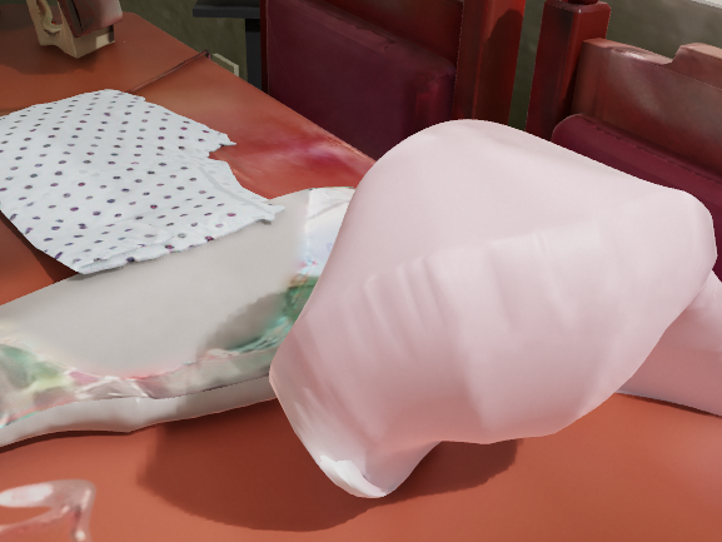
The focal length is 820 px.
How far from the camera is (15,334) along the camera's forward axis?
52.1cm

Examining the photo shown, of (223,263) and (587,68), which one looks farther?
(587,68)

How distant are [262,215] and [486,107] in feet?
0.755

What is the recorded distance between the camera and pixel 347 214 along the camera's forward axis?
1.283 feet

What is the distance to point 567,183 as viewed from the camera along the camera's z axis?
0.376 m

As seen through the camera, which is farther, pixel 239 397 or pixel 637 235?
pixel 239 397

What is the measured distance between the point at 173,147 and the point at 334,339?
53.1cm

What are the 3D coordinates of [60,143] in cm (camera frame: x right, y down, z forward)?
(-29.0, -12.3, 79.6)

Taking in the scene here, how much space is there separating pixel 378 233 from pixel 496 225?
53 millimetres

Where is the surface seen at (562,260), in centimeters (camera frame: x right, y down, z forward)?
(8.4, -0.4, 34.3)

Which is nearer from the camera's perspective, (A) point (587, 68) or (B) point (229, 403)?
(B) point (229, 403)

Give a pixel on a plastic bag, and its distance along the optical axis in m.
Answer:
[402,327], 0.339 m

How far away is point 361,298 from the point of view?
0.340 metres

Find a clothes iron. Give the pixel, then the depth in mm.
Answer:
(83, 34), 1053 mm

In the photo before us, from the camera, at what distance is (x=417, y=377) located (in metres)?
0.352

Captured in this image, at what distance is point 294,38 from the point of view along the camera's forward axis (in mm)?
947

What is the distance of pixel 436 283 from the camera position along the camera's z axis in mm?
334

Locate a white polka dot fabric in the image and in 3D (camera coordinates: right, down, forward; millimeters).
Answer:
(127, 194), at (-205, -67, 722)

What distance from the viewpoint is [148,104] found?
904 mm

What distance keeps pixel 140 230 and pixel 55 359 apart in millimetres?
181
